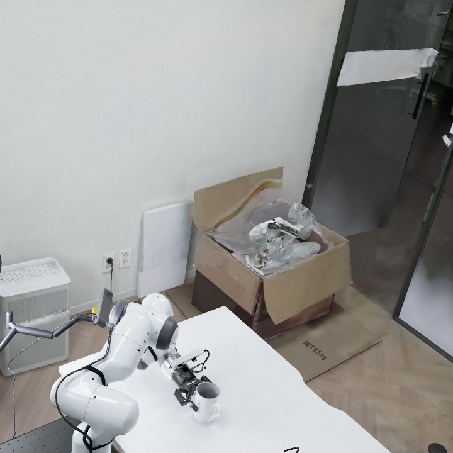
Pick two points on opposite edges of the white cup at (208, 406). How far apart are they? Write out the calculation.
Physical span ≈ 14.3 cm
Endpoints: (208, 382), (208, 422)
Apparent span = 422 − 382 = 40 px
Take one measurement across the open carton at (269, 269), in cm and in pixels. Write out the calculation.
Physical span ≈ 92.9 cm
Endpoints: (243, 176), (287, 330)
Apparent span = √((287 − 243)² + (330 − 176)²) = 160 px
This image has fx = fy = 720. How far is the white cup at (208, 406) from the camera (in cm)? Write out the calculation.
Depth = focal length × physical span ÷ apparent span = 720 × 14.3 ÷ 40 = 257.4 cm
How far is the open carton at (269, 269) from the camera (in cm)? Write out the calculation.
Depth = focal length × physical span ÷ apparent span = 720 × 92.9 ÷ 160 = 418.1 cm
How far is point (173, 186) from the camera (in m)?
4.11
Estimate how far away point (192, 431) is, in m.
2.49
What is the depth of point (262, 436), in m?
2.51
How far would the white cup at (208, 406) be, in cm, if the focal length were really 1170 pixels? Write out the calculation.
Depth = focal length × physical span ÷ apparent span = 1170 × 14.3 ÷ 40 = 418.3 cm
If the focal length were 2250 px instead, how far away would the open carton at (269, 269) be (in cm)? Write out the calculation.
Depth = focal length × physical span ÷ apparent span = 2250 × 92.9 ÷ 160 = 1306.4 cm
